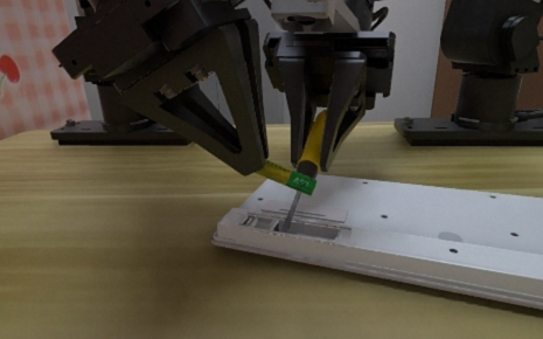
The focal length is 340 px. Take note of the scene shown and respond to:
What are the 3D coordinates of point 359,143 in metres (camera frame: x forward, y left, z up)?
(0.430, -0.110, 0.033)

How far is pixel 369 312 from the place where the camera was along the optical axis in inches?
6.68

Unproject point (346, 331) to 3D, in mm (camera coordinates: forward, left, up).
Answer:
(160, -35, -76)

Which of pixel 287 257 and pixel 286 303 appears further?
pixel 287 257

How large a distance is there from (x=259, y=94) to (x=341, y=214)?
0.10m

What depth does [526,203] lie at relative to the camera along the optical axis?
0.24 meters

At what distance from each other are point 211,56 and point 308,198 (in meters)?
0.14

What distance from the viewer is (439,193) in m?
0.27

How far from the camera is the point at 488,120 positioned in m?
0.39

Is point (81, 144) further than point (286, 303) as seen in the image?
Yes

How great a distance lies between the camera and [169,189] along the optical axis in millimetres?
319

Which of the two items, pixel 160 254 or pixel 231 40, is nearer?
pixel 231 40

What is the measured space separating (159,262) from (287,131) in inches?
12.40

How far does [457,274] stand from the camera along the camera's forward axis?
0.561ft

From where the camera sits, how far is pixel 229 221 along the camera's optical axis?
219mm

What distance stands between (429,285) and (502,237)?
68mm

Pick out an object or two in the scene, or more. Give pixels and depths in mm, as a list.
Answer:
- white keyboard (381, 232): 200 mm

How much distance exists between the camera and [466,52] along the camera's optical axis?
0.37 metres
